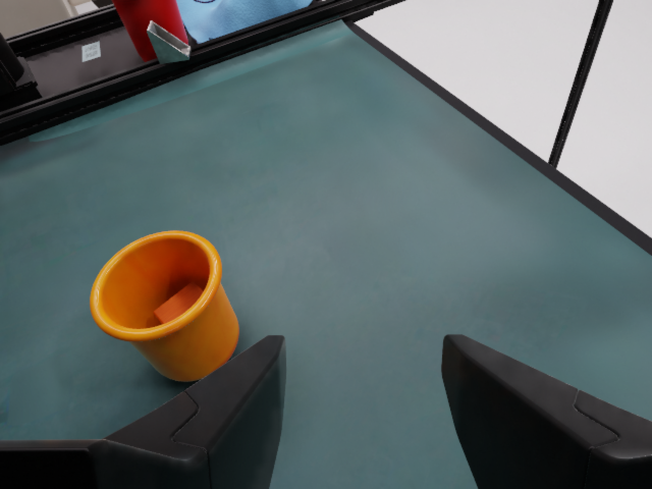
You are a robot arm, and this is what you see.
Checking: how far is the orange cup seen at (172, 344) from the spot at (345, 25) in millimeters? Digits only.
387

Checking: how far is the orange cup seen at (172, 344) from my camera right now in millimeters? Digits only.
210

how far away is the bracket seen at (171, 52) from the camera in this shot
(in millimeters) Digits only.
425

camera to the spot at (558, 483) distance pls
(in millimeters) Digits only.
62

